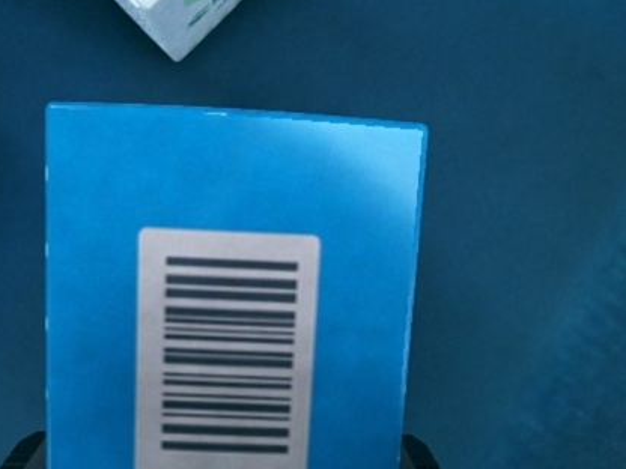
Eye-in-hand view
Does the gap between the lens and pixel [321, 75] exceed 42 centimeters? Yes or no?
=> no
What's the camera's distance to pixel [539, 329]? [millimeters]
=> I'd say 303 millimeters.
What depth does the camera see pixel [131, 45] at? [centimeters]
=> 27.1 centimeters or so.
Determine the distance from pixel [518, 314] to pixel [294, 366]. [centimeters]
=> About 21.4 centimeters.
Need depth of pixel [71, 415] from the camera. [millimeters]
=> Roughly 105 millimeters.
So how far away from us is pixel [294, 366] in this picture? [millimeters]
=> It's roughly 106 millimeters from the lens.
